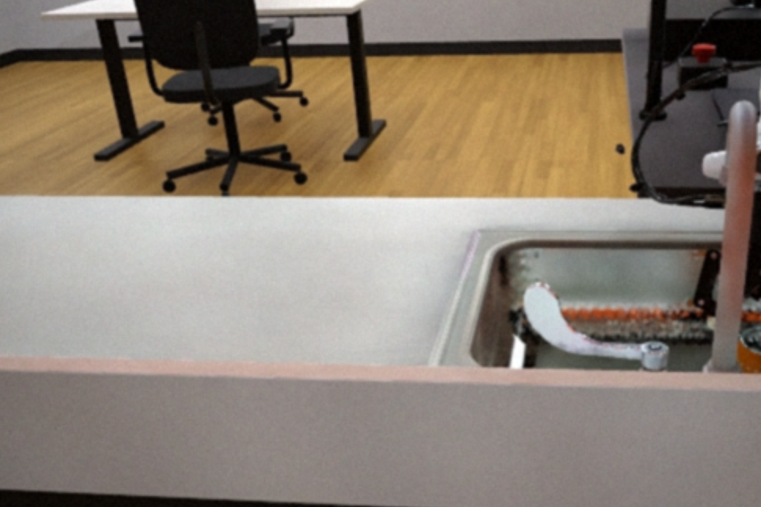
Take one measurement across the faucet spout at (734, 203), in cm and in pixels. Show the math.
True size ≈ 19.3 cm
Edges: (721, 367), (743, 100)
Size in pixels = sqrt((743 - 721)^2 + (367 - 100)^2) = 268 px
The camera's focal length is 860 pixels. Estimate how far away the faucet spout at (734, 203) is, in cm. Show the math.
Distance from the camera = focal length * true size / size in pixels = 860 * 19.3 / 268 = 61.9 cm
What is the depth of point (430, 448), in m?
0.577
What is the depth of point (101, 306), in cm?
90.2
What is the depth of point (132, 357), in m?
0.803
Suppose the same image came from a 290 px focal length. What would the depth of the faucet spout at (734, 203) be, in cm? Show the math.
Distance from the camera = focal length * true size / size in pixels = 290 * 19.3 / 268 = 20.9 cm
